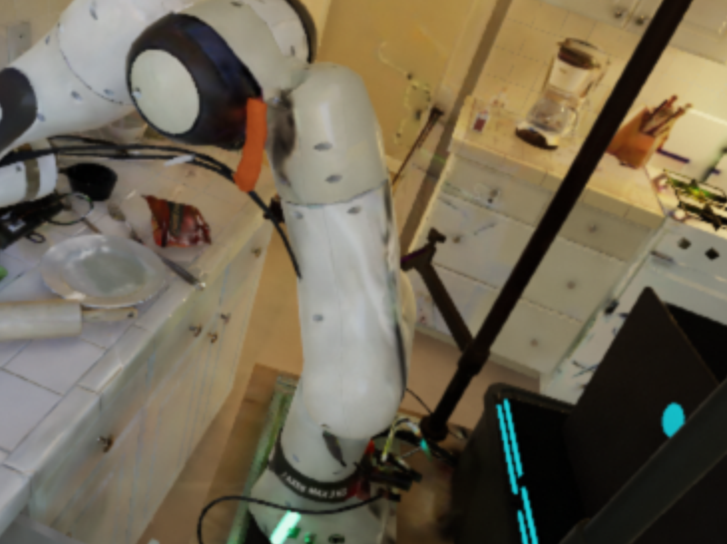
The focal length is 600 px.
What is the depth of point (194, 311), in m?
1.210
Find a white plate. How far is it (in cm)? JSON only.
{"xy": [114, 273], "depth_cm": 107.6}
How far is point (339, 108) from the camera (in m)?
0.506
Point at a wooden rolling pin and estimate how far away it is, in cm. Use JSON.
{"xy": [20, 319], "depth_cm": 87.9}
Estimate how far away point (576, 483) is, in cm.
77.7
